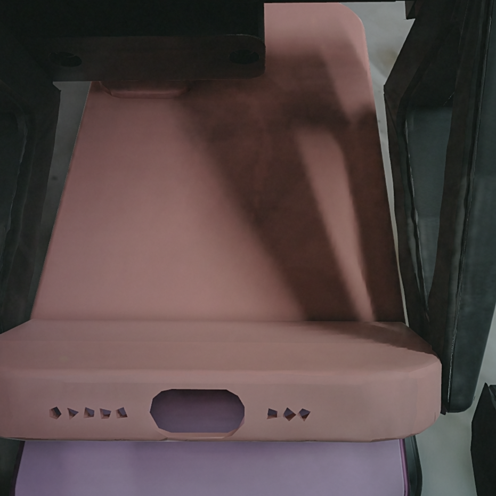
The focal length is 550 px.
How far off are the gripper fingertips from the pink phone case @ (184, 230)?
around 4.1 cm
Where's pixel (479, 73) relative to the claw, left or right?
right
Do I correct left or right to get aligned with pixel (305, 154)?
right
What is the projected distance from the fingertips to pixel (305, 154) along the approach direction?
around 5.6 cm
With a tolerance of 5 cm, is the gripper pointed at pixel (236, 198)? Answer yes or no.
yes
